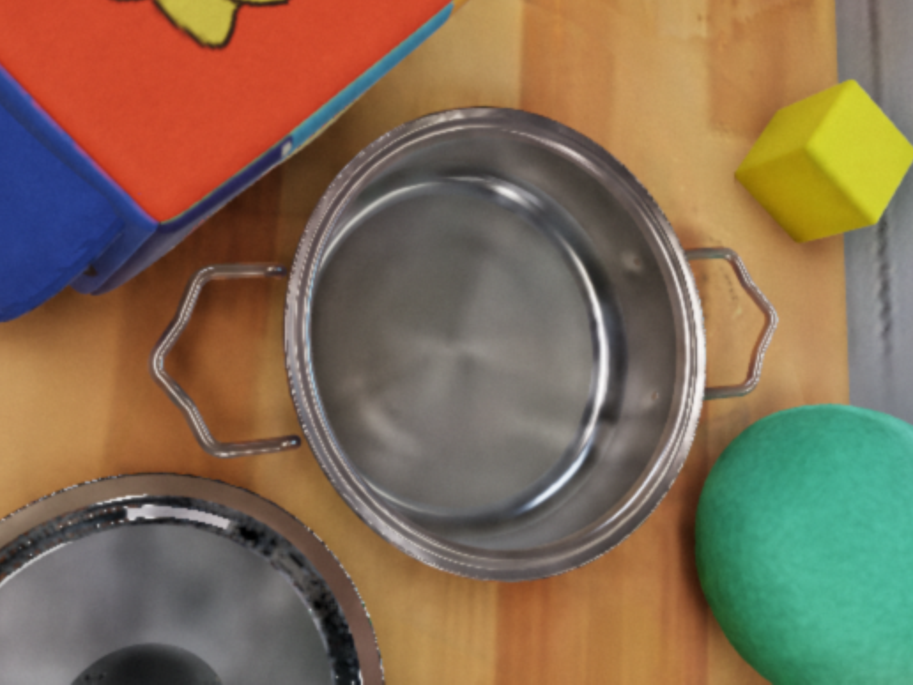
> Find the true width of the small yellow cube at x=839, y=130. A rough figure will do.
about 0.04 meters
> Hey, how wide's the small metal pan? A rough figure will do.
about 0.10 meters
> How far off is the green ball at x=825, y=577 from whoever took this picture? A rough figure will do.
about 0.21 meters
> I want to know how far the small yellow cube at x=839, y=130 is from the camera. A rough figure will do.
about 0.26 meters
